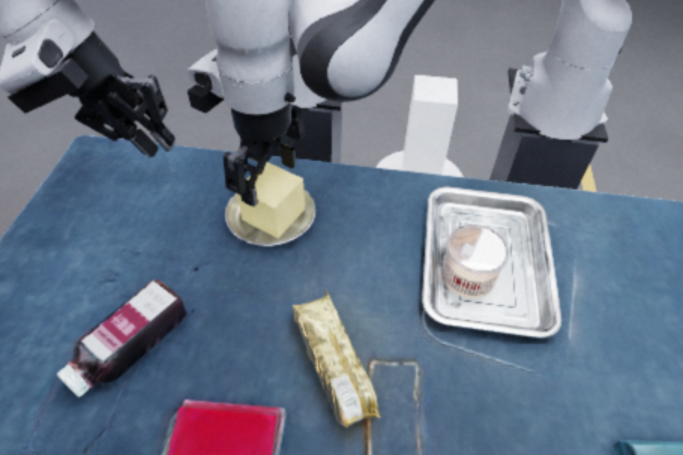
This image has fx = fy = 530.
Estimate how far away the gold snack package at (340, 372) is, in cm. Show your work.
Real size ≈ 15.5 cm
Edge pixels: (308, 301), (362, 418)
Size in the image = √((362 - 308)² + (418 - 301)²) = 129 px
Depth = focal length · real size / size in the image = 530 · 15.5 / 129 = 63.7 cm
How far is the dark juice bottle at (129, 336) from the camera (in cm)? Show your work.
Real size ≈ 6.5 cm
Edge pixels: (109, 314), (145, 354)
Size in the image = √((145 - 109)² + (354 - 314)²) = 54 px
Depth = focal length · real size / size in the image = 530 · 6.5 / 54 = 63.8 cm
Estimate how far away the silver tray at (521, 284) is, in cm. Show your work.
Real size ≈ 18.4 cm
Edge pixels: (425, 258), (553, 265)
Size in the image = √((553 - 425)² + (265 - 258)²) = 128 px
Depth = focal length · real size / size in the image = 530 · 18.4 / 128 = 76.2 cm
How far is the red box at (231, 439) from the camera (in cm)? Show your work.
Real size ≈ 12.1 cm
Edge pixels: (171, 435), (280, 444)
Size in the image = √((280 - 171)² + (444 - 435)²) = 109 px
Depth = focal length · real size / size in the image = 530 · 12.1 / 109 = 58.8 cm
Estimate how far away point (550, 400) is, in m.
0.637
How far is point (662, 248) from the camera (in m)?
0.806
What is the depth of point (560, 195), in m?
0.874
